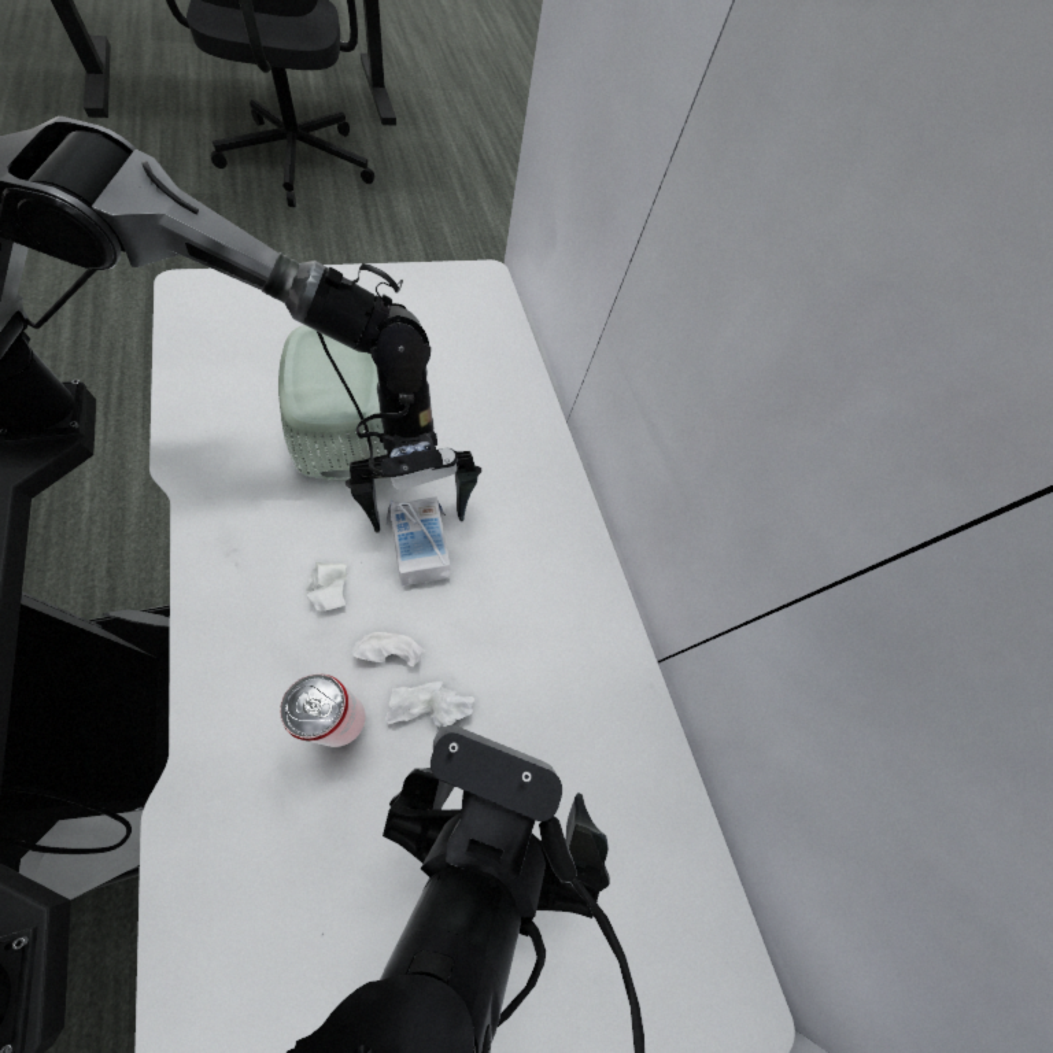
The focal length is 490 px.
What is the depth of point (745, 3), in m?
0.356
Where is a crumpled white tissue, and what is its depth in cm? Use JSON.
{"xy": [331, 577], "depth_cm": 62.5}
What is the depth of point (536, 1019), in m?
0.476
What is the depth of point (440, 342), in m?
0.837
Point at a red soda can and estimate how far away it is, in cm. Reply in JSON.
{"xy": [328, 713], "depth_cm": 43.2}
